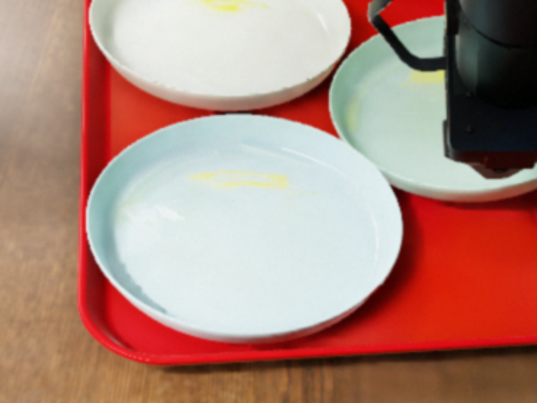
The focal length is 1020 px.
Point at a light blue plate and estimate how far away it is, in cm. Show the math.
Location: (182, 224)
Edge pixels: (86, 229), (403, 229)
Span in pixels = 403 - 86 = 317 px
True span ≈ 18.6 cm
Depth = focal length × true span / span in pixels = 1020 × 18.6 / 317 = 59.8 cm
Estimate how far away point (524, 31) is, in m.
0.440
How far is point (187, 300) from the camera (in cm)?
58.0
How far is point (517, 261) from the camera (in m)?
0.637
